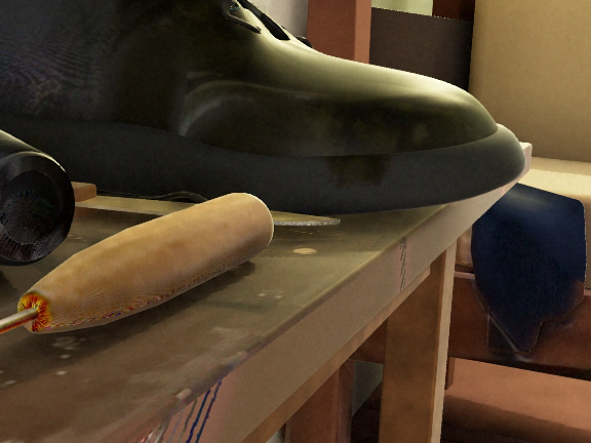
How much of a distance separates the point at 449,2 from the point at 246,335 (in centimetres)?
157.5

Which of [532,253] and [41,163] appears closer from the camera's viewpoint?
[41,163]

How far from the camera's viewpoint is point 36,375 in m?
0.150

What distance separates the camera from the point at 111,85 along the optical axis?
1.057 ft

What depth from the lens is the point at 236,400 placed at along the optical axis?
163mm

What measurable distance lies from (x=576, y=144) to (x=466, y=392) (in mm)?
654

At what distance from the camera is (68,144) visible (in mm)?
332

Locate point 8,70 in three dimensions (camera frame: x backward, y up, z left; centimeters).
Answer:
(-34.5, 6.7, 12.7)

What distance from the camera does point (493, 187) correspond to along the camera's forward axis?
11.35 inches

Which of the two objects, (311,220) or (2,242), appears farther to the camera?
(311,220)

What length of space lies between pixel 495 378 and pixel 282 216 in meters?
1.724

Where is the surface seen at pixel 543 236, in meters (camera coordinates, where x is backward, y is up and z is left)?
(-1.008, -0.019, -0.321)

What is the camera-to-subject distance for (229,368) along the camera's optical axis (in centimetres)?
15.9

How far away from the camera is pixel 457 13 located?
1.631 m

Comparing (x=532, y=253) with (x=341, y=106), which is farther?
(x=532, y=253)

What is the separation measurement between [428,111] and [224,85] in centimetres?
7.6

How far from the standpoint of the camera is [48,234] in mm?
201
